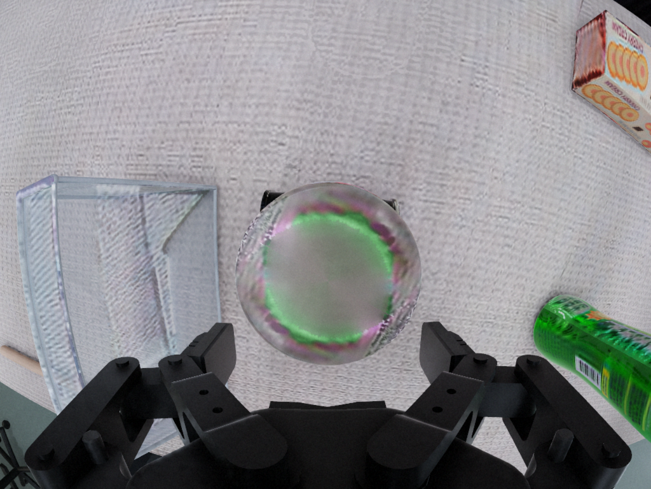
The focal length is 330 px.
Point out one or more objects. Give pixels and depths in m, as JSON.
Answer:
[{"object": "green bottle", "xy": [592, 341], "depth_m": 0.181}, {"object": "wooden drumstick", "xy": [20, 358], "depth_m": 0.268}]

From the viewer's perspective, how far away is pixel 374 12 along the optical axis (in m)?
0.229

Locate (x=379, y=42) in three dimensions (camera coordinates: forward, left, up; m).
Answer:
(0.233, -0.045, 0.167)

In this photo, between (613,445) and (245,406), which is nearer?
(613,445)

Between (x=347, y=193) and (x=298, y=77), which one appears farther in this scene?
(x=298, y=77)

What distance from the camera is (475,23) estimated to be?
227 millimetres

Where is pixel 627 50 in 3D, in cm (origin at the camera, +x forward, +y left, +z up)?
(17.3, -28.4, 18.2)

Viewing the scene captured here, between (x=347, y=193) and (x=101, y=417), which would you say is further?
(x=347, y=193)

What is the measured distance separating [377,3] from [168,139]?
0.215m

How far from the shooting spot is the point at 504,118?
23.9cm

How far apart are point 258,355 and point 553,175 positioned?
0.312m

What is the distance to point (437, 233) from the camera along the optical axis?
0.829 ft

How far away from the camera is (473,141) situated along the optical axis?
0.795 ft

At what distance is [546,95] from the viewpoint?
0.768 ft

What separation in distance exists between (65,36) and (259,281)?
1.225 feet

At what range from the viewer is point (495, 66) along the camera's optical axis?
0.763ft

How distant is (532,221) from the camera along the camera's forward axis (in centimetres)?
25.0

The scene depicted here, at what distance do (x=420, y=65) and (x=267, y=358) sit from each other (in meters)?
0.280
